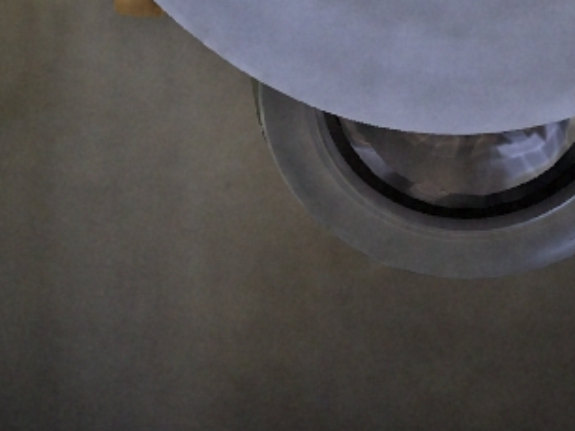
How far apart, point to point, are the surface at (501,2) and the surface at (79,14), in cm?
about 10.2 cm

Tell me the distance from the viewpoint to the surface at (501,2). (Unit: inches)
about 7.1 in

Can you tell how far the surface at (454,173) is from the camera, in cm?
about 23.5 cm

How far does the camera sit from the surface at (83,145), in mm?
about 226 mm

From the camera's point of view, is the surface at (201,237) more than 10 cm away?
yes

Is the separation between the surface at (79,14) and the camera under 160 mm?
no

